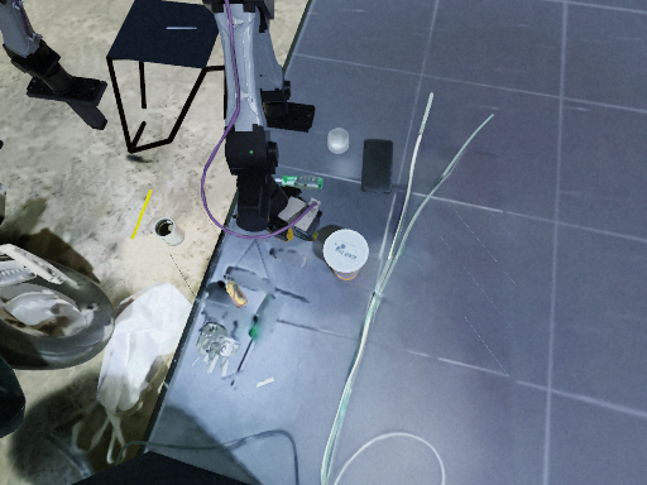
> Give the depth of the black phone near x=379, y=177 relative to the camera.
91.2 cm.
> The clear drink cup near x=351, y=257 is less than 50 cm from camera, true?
No.
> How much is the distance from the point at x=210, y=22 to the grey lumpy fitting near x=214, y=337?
88.3 cm.
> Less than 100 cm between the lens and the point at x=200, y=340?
Yes.
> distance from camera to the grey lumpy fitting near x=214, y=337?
73.9 cm.
